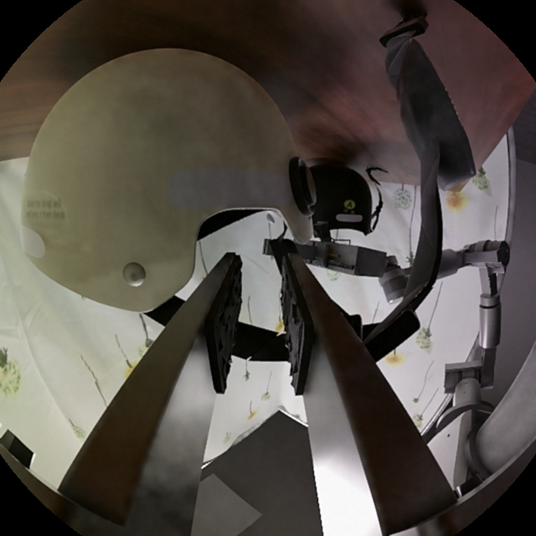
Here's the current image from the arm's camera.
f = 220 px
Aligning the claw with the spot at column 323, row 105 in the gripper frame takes 65 mm right and 141 mm up.
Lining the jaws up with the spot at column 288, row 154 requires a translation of 16 mm right and 60 mm up.
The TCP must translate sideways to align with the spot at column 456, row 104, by 172 mm right.
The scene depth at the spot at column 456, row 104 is 110 mm.
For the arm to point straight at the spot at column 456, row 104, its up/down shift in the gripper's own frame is 138 mm up.
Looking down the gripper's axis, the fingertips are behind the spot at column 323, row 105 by 151 mm.
